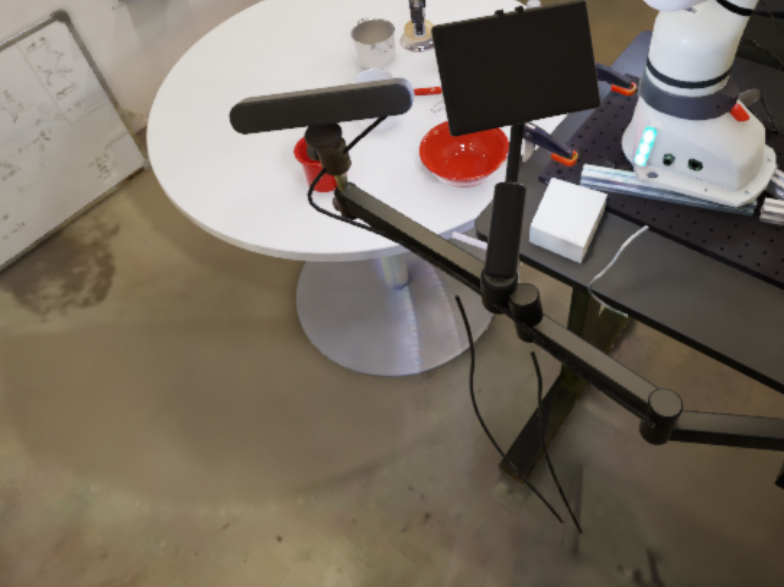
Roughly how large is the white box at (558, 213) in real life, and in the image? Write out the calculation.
Actual size ≈ 8.8 cm
Opposite edges: (539, 205), (595, 229)
Size in the image = √((595 - 539)² + (229 - 205)²) = 61 px
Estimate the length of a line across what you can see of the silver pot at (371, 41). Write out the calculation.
Actual size ≈ 8.6 cm
Opposite edges: (354, 44), (394, 41)
Size in the image = √((394 - 354)² + (44 - 41)²) = 40 px
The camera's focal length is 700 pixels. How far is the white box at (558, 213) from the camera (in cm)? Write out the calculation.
Depth = focal length · actual size / size in the image = 700 · 8.8 / 61 = 101.0 cm
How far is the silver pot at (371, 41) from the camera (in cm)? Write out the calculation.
Depth = focal length · actual size / size in the image = 700 · 8.6 / 40 = 150.5 cm
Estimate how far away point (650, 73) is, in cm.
97.2
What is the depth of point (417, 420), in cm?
178.9
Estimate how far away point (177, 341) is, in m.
2.008
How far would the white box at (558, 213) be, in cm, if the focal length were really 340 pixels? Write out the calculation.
Depth = focal length · actual size / size in the image = 340 · 8.8 / 61 = 49.0 cm
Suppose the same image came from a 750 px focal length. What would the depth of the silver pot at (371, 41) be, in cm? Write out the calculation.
Depth = focal length · actual size / size in the image = 750 · 8.6 / 40 = 161.2 cm
